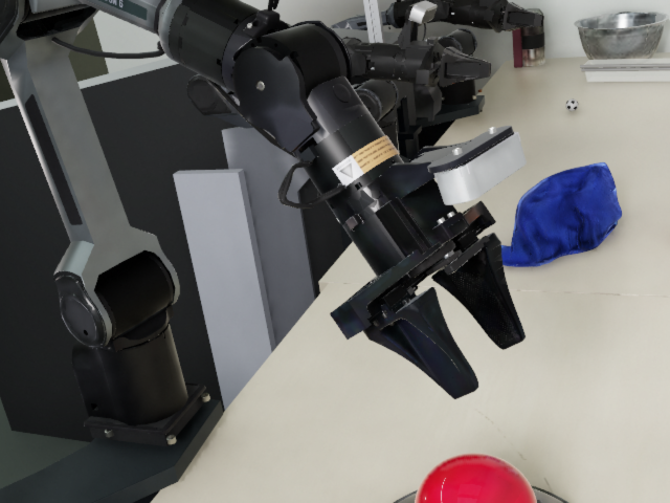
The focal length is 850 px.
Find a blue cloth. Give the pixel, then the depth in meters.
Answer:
(584,193), 1.151 meters

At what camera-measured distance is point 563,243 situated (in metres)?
1.127

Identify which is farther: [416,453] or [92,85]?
[92,85]

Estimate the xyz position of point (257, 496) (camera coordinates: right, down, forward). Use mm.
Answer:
(-70, 219, 759)

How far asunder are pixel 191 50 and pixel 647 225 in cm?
81.4

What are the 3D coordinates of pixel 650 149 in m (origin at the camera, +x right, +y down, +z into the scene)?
(0.551, -0.178, 1.463)

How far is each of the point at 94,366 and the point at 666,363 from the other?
0.569 m

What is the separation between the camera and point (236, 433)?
85.3 cm

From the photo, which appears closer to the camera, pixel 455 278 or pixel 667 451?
pixel 455 278

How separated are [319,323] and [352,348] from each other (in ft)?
0.265

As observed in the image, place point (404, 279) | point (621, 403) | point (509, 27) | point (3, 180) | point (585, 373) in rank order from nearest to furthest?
point (404, 279)
point (621, 403)
point (585, 373)
point (509, 27)
point (3, 180)

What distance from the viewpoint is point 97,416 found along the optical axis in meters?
0.826

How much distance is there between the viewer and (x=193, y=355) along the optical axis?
1.944 meters

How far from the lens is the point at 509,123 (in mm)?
1723

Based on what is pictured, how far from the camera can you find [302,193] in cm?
165.1

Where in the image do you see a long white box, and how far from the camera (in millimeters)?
(612, 67), 1887 millimeters

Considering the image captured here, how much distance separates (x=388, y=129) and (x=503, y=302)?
822mm

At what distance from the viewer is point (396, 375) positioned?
35.82 inches

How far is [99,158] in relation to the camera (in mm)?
748
